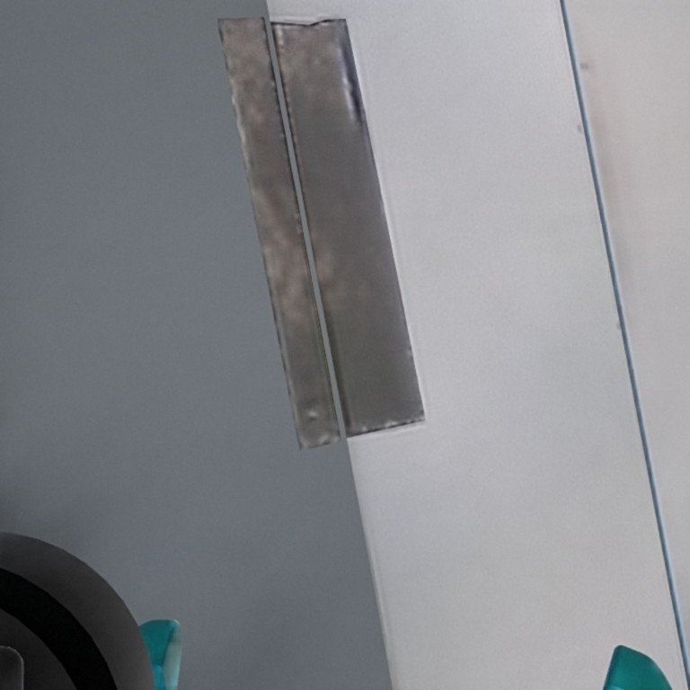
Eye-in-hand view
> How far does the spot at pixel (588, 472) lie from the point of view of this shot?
11.5 in
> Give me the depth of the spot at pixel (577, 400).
11.5 in
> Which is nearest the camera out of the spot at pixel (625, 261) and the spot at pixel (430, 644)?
the spot at pixel (430, 644)
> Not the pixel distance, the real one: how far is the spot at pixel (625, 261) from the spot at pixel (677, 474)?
3.7 in
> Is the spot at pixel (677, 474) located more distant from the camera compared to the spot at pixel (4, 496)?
yes
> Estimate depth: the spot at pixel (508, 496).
10.7 in
